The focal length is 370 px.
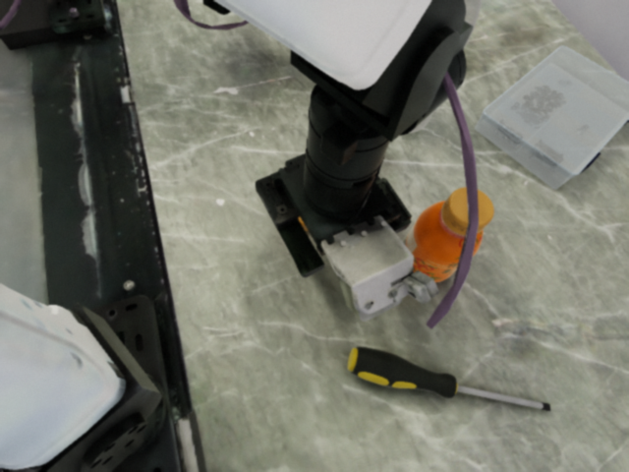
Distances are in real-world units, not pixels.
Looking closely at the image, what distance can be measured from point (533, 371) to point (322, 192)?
0.958ft

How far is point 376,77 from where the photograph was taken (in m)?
0.150

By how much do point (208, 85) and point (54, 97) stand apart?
198mm

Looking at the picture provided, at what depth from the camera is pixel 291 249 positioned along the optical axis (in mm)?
326

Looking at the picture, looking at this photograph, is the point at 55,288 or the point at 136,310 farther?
the point at 55,288

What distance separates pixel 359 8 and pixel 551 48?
2.101 ft

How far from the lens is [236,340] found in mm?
373

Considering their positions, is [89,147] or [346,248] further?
[89,147]

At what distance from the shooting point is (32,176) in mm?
437

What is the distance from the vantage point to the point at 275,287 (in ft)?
1.309

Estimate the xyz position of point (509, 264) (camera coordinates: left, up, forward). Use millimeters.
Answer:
(-225, -32, 428)

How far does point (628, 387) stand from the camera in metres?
0.377

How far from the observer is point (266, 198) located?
0.340 m

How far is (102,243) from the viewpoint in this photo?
0.406 metres

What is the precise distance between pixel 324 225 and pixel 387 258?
0.059 meters

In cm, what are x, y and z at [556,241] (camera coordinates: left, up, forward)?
(-29.0, -0.6, 44.4)

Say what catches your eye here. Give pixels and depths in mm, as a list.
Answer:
- clear plastic case [555,131]: 471 mm
